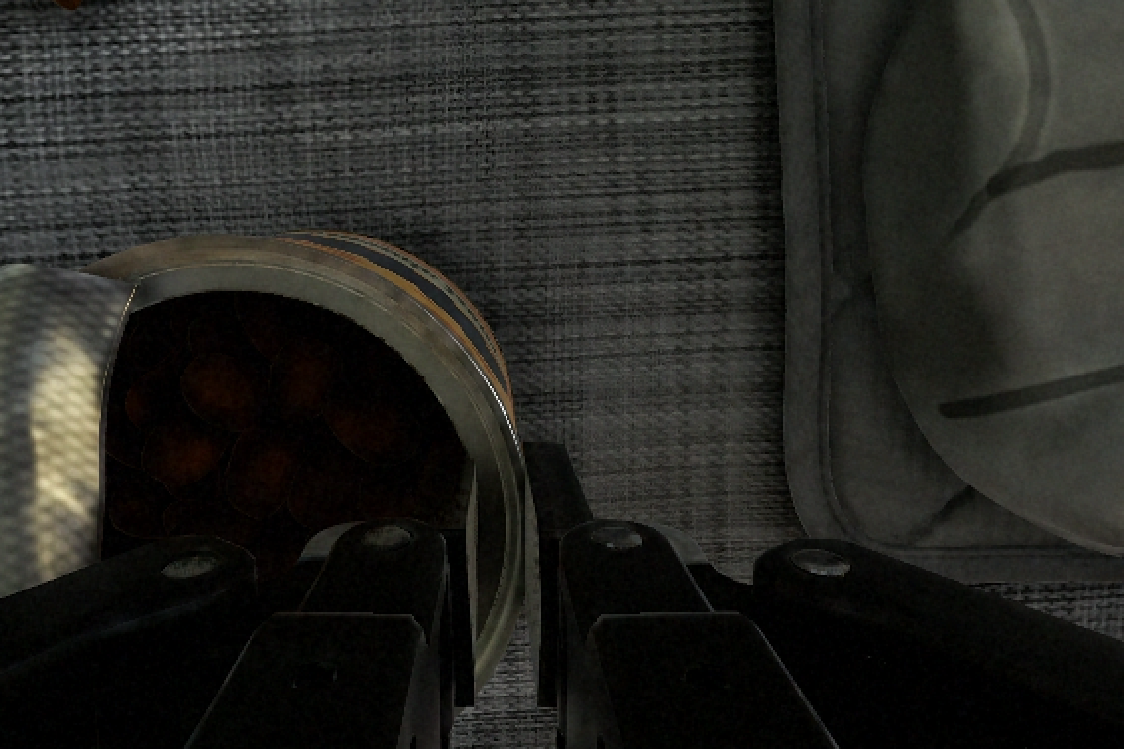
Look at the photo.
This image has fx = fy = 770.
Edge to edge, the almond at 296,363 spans 10 mm.
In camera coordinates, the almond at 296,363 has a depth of 132 mm.
